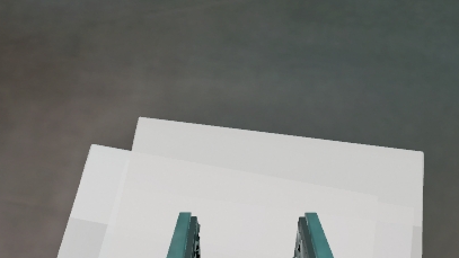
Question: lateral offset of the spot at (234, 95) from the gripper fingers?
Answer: left: 0.5 centimetres

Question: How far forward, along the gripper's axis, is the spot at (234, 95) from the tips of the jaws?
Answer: around 8.8 centimetres

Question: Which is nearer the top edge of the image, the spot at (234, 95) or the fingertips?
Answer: the spot at (234, 95)

